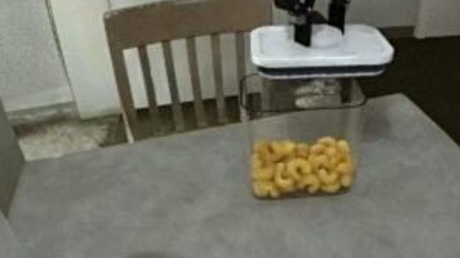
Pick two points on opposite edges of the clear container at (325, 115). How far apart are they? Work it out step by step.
Real size ≈ 14.8 cm
Edge pixels: (245, 137), (361, 137)
Size in the image = 361 − 245 = 116 px
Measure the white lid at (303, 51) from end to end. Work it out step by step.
Real size ≈ 15.8 cm
Edge pixels: (250, 53), (392, 48)
Size in the image = √((392 − 250)² + (53 − 48)²) = 142 px
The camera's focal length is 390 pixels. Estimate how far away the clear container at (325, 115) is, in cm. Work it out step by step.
Distance from the camera = focal length × real size ÷ size in the image = 390 × 14.8 ÷ 116 = 49.8 cm
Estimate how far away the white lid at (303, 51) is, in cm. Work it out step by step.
Distance from the camera = focal length × real size ÷ size in the image = 390 × 15.8 ÷ 142 = 43.4 cm
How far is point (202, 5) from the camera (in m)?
0.94
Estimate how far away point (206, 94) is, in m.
2.23
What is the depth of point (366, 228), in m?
0.50
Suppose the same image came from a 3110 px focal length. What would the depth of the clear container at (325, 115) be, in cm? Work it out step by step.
Distance from the camera = focal length × real size ÷ size in the image = 3110 × 14.8 ÷ 116 = 396.8 cm
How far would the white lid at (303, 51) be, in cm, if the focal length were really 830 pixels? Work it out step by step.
Distance from the camera = focal length × real size ÷ size in the image = 830 × 15.8 ÷ 142 = 92.4 cm
